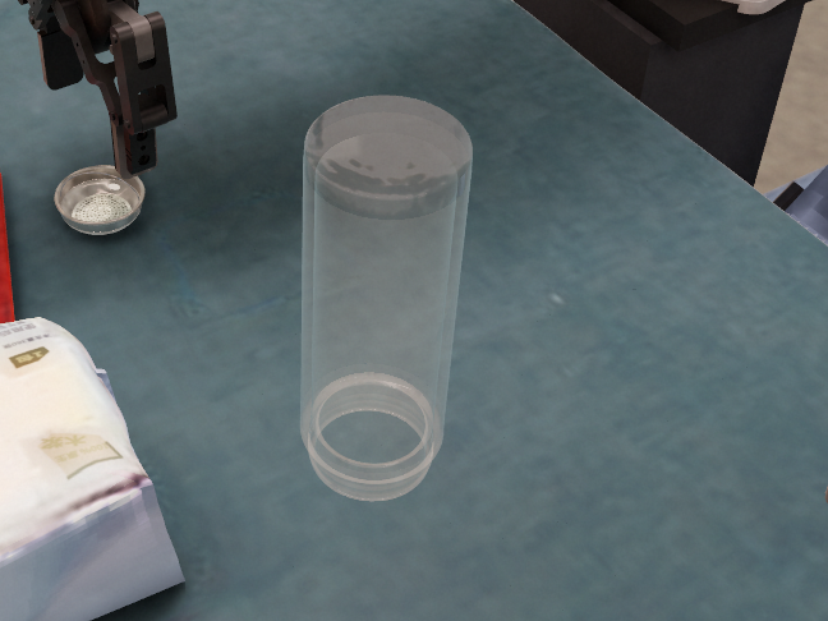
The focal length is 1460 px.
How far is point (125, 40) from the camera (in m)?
0.688
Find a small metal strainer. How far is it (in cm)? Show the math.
Location: (122, 201)
Endpoints: (54, 199), (143, 199)
Span in pixels = 143 − 54 = 89 px
True span ≈ 5.0 cm
Distance = focal length × true span / span in pixels = 1460 × 5.0 / 89 = 82.0 cm
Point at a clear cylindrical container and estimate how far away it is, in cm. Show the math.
Location: (363, 277)
Endpoints: (301, 297), (457, 299)
Span in pixels = √((457 − 301)² + (299 − 297)²) = 156 px
True span ≈ 6.5 cm
Distance = focal length × true span / span in pixels = 1460 × 6.5 / 156 = 60.8 cm
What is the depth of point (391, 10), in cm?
98.8
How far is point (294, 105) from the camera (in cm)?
91.2
